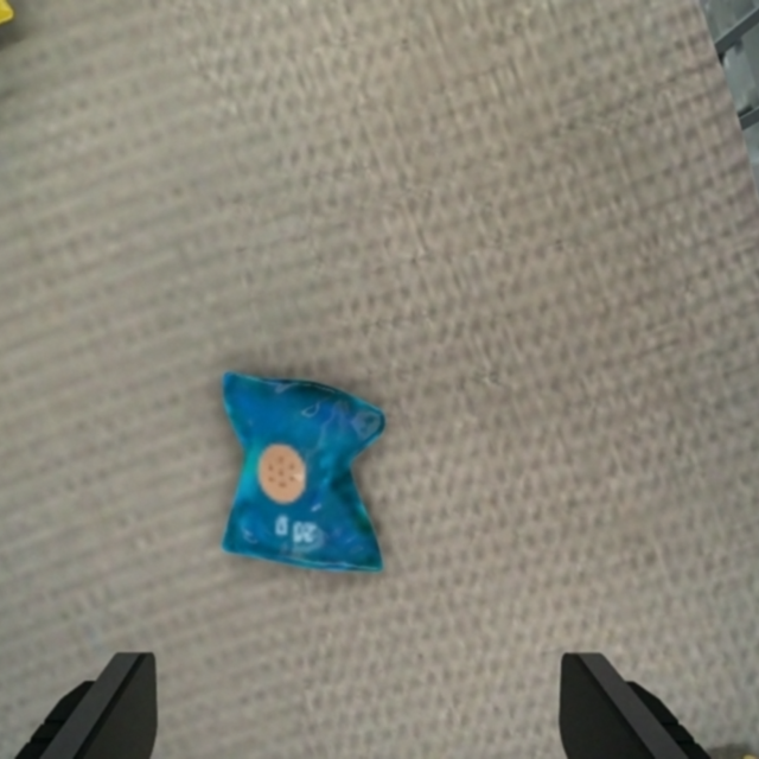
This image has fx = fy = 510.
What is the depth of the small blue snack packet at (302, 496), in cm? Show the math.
Physical span ≈ 8.1 cm
Edge pixels: (301, 566), (304, 379)
Span in pixels = √((304 - 301)² + (566 - 379)²) = 187 px
Distance from the camera = focal length · physical span / span in pixels = 510 · 8.1 / 187 = 22.1 cm
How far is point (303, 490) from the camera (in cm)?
20.9
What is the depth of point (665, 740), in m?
0.081
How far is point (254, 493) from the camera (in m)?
0.217
